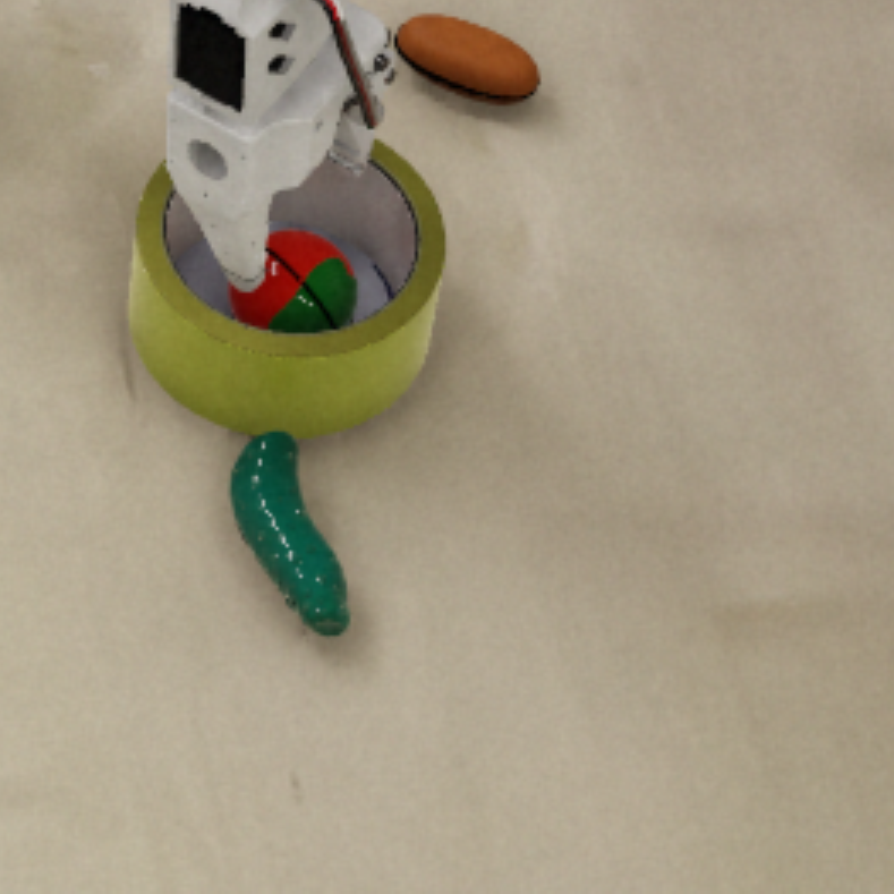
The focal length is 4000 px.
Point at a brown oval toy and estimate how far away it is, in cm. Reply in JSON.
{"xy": [508, 79], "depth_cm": 134.5}
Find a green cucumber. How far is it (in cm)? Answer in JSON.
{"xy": [270, 463], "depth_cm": 123.9}
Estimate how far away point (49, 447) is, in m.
1.27
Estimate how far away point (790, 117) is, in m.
1.36
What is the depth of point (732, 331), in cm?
130.5
